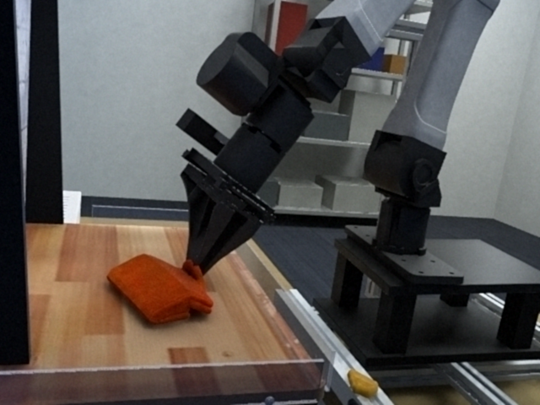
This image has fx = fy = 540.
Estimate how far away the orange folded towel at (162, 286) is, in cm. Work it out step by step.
Physical size ≈ 7.6 cm
Edge pixels: (124, 295), (203, 277)
Size in pixels = √((203 − 124)² + (295 − 277)²) = 81 px
Distance = focal length × physical size / size in pixels = 540 × 7.6 / 81 = 50.7 cm
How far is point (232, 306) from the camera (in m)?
0.522
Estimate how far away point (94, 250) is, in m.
0.629
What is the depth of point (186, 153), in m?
0.571
